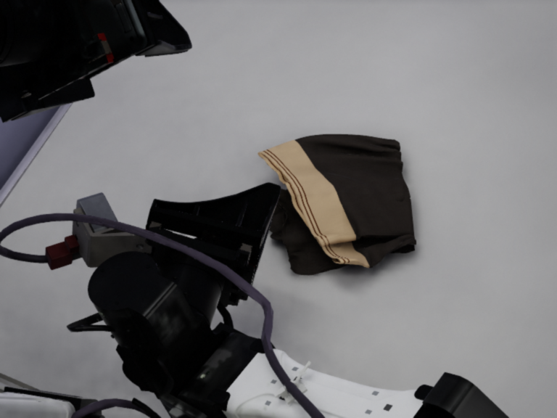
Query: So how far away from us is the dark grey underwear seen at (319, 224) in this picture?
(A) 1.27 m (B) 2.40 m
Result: (A) 1.27 m
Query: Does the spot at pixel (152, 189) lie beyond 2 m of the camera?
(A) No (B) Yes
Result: (A) No
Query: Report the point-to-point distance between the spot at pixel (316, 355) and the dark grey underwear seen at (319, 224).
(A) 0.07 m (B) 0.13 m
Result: (B) 0.13 m
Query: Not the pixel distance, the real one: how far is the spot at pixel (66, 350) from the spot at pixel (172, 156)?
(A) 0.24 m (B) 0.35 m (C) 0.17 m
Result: (A) 0.24 m
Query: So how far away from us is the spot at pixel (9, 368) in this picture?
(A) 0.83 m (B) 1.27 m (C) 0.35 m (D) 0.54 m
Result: (B) 1.27 m
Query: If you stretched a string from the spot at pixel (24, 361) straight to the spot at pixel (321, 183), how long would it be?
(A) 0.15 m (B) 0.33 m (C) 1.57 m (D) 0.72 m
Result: (B) 0.33 m
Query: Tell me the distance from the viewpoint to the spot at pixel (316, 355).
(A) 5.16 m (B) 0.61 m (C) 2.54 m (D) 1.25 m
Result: (D) 1.25 m
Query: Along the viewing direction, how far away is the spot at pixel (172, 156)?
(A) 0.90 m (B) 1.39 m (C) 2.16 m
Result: (B) 1.39 m
